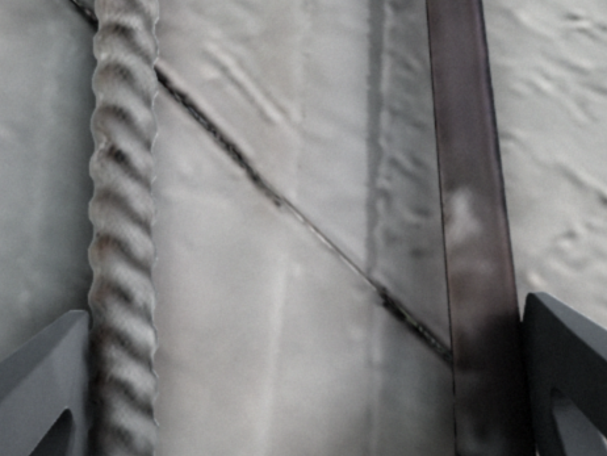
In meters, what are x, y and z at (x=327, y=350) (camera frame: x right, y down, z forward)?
(0.004, 0.020, 0.121)

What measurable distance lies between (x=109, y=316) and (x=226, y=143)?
3.5 centimetres

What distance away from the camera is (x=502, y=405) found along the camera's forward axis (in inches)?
4.49

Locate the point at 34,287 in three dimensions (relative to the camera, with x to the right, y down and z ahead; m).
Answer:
(-0.045, 0.010, 0.123)

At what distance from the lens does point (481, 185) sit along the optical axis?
11.8 cm

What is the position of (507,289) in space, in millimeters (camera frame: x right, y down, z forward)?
(33, 10, 116)

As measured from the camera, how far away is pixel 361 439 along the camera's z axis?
0.120 meters

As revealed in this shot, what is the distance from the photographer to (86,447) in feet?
0.362

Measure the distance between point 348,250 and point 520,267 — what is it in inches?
1.16

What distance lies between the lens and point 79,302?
123mm

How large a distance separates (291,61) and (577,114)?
52mm

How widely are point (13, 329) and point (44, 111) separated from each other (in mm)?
37

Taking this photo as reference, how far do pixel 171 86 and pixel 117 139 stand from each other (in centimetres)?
1.8

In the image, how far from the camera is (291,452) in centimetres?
12.0

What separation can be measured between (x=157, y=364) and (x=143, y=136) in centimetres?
3.7

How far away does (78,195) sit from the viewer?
12.5 centimetres

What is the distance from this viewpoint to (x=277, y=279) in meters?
0.123

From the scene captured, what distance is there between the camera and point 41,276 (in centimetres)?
12.3
